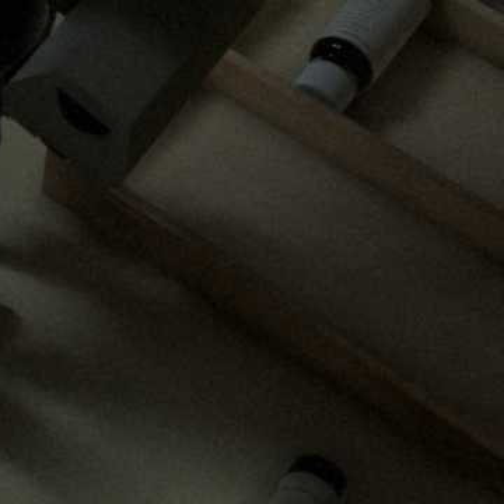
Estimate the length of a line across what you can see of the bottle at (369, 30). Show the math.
Real size ≈ 2.8 cm
Endpoints: (341, 9), (397, 52)
Size in the image = √((397 − 341)² + (52 − 9)²) = 71 px
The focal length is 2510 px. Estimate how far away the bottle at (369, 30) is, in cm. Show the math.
Distance = focal length × real size ÷ size in the image = 2510 × 2.8 ÷ 71 = 99.0 cm
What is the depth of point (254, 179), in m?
0.958
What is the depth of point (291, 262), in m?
0.933
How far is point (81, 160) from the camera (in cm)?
72.8
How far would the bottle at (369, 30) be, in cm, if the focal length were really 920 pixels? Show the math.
Distance = focal length × real size ÷ size in the image = 920 × 2.8 ÷ 71 = 36.3 cm
